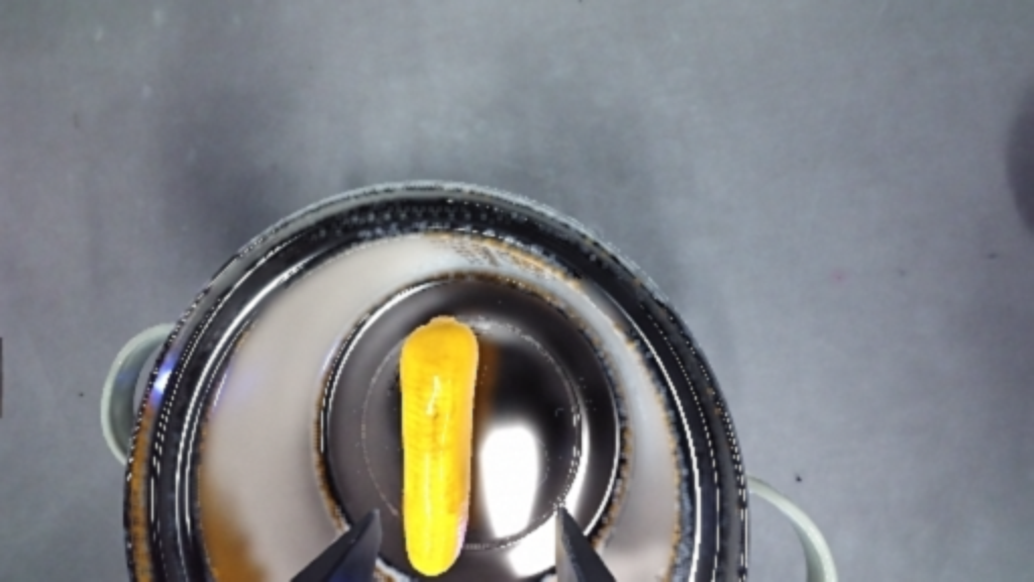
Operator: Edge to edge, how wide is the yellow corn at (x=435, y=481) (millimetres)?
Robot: 35mm.
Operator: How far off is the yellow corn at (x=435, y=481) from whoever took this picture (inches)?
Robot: 7.3in.
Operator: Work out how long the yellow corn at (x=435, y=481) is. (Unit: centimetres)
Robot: 12.6cm.
